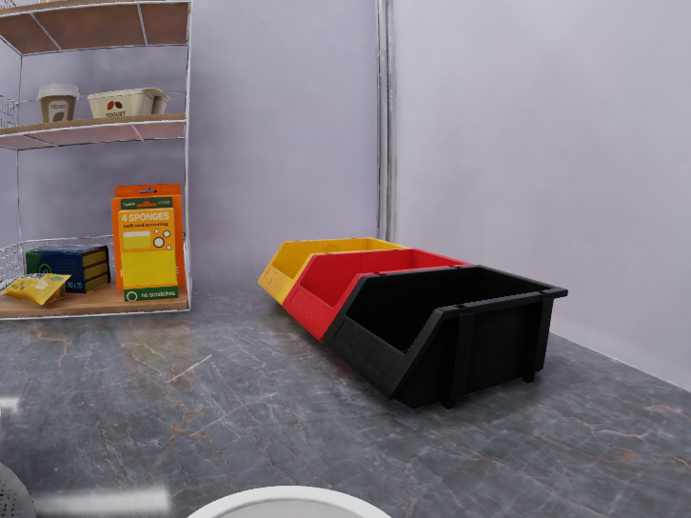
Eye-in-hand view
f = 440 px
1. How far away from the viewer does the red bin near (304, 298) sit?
around 0.46 meters
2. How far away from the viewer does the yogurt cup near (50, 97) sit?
around 0.52 meters
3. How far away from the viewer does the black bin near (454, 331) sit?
around 0.30 meters
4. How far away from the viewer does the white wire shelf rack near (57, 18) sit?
around 0.44 meters
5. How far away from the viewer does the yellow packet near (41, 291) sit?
around 0.47 meters
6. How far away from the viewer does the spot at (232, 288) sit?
around 0.65 meters
